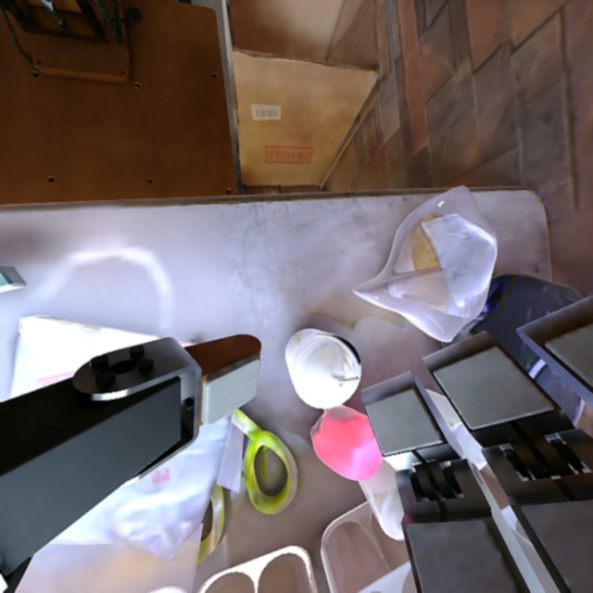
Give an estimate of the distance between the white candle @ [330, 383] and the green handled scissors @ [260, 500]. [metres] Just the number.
0.101

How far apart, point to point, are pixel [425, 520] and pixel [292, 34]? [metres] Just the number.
0.787

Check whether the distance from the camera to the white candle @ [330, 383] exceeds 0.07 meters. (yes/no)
Yes

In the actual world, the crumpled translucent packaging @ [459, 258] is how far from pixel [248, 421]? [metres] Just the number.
0.164

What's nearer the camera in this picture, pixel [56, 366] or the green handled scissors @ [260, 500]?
pixel [56, 366]

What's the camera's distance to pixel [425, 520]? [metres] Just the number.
0.073

